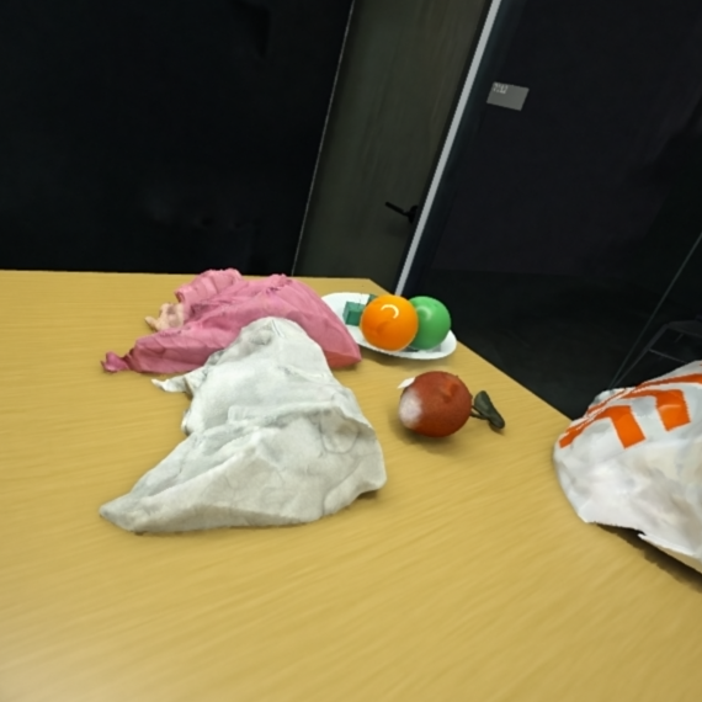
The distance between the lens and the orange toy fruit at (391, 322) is 0.641 metres.
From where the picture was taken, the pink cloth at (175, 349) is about 0.513 metres away.
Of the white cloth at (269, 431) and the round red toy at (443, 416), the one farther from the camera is the round red toy.
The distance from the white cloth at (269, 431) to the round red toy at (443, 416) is 0.197 metres.
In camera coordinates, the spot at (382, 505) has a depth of 0.426 metres.
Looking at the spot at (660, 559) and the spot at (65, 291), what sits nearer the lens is the spot at (660, 559).
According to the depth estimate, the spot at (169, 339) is 0.512 metres from the camera.
